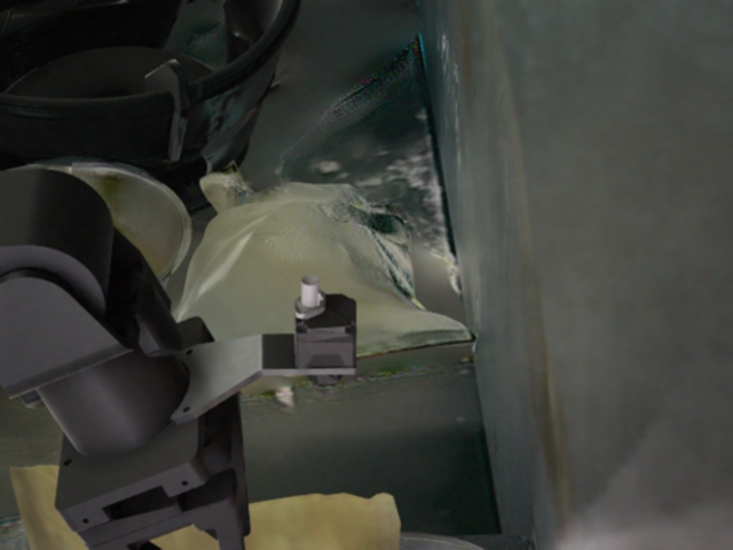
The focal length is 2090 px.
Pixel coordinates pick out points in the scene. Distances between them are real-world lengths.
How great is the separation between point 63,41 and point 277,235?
1.324ft

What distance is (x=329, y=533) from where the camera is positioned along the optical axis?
0.95 meters

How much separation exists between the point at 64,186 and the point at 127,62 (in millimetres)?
831

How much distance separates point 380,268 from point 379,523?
45.4 cm

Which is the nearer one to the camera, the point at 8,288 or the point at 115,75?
the point at 8,288

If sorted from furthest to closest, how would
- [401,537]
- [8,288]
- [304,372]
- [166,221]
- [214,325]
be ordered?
1. [166,221]
2. [214,325]
3. [401,537]
4. [304,372]
5. [8,288]

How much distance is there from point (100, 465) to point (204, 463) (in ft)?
0.16

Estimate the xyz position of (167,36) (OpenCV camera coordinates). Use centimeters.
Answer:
(-16.2, -19.4, 170.1)

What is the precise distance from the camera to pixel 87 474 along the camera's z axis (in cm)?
85.9

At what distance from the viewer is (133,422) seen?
0.85 meters

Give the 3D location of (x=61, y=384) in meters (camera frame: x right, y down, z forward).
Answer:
(-0.123, 0.044, 0.841)

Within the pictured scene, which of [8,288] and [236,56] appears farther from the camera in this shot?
[236,56]

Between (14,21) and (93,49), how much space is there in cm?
6.6

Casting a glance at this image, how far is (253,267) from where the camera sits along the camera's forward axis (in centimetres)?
136.6

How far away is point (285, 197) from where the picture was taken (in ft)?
4.79

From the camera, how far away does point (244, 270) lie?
1365mm

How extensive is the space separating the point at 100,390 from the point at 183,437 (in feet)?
0.13

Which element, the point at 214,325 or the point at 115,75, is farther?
the point at 115,75

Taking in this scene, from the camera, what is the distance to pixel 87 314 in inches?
31.91

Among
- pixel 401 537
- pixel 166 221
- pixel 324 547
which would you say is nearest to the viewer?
pixel 324 547

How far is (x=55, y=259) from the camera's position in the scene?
0.81 m

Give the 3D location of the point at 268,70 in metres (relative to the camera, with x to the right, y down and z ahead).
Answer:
(-0.071, -0.149, 1.523)

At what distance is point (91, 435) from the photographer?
2.812ft
